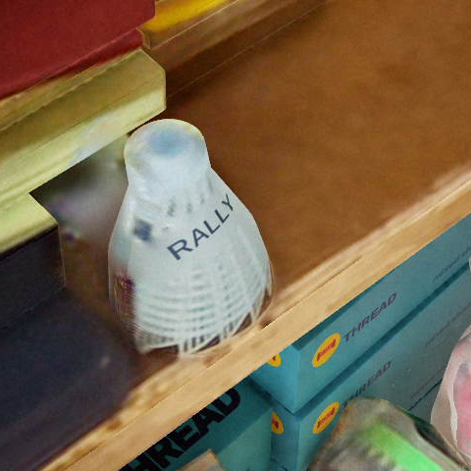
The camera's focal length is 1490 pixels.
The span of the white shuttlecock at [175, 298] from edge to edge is forty-three millimetres.
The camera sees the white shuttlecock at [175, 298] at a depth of four hundred fourteen millimetres.
